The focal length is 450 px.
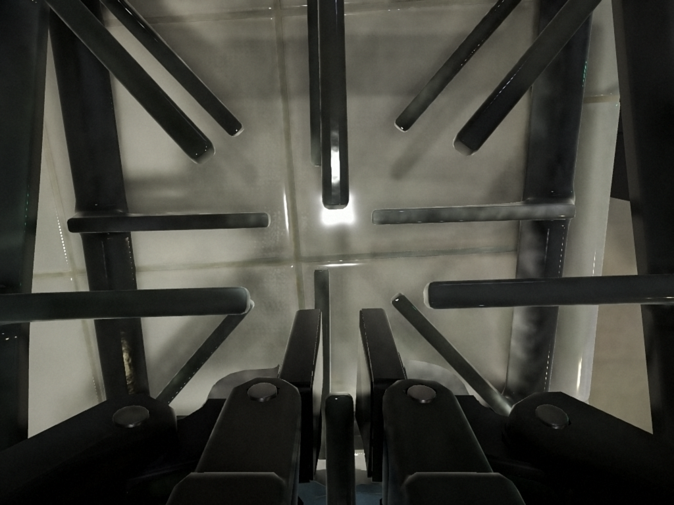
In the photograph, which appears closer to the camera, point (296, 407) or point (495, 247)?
point (296, 407)

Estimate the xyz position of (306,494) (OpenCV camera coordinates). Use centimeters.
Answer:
(-1.6, 12.9, 24.0)

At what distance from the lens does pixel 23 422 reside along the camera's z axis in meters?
0.133

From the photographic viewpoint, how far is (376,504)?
233 millimetres

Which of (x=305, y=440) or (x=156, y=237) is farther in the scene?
(x=156, y=237)

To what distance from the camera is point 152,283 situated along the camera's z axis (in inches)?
8.86

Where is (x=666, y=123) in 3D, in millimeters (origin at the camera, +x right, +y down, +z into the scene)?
(97, -38, 132)

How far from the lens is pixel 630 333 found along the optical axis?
48.13 inches

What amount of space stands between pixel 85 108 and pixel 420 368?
0.617 feet

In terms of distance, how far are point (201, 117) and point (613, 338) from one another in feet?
4.398

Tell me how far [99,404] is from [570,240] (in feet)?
0.703

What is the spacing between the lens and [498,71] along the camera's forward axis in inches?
7.92

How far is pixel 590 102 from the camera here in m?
0.203

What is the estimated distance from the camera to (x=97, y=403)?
0.793ft

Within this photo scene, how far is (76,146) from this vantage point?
0.200m

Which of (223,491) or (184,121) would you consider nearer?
(223,491)

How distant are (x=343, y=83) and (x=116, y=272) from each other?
160mm
